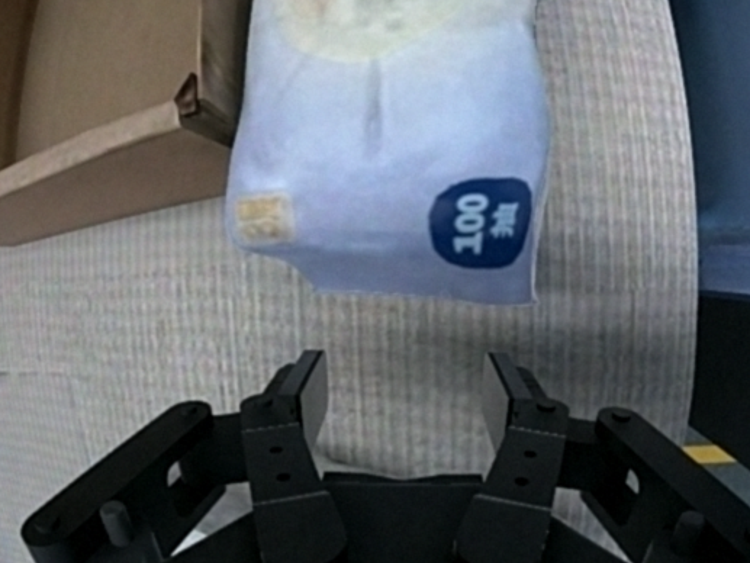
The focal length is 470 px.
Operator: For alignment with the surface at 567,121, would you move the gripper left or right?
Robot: right
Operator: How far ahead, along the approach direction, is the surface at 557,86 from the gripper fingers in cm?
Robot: 10.0
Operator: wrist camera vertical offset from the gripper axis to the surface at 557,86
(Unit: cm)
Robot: 11.9 up
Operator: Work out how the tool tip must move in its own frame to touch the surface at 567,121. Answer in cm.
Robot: 8.2 right / 10.0 up / 9.6 forward
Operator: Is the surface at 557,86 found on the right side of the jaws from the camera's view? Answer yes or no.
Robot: yes
